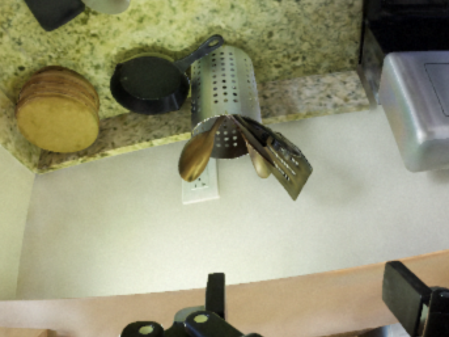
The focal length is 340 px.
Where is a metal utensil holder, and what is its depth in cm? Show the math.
Position in the image: (241, 63)
Endpoints: (191, 94), (255, 83)
Span in the image = √((255 − 191)² + (94 − 83)²) = 65 px
Real span ≈ 11.1 cm
Depth = focal length × real span / span in the image = 340 × 11.1 / 65 = 58.1 cm
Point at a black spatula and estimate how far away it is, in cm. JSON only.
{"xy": [54, 5], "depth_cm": 43.2}
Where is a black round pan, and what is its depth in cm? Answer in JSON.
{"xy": [128, 85], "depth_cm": 64.2}
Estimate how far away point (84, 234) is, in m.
0.628
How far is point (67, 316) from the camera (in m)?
0.235
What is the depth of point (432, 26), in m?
0.508
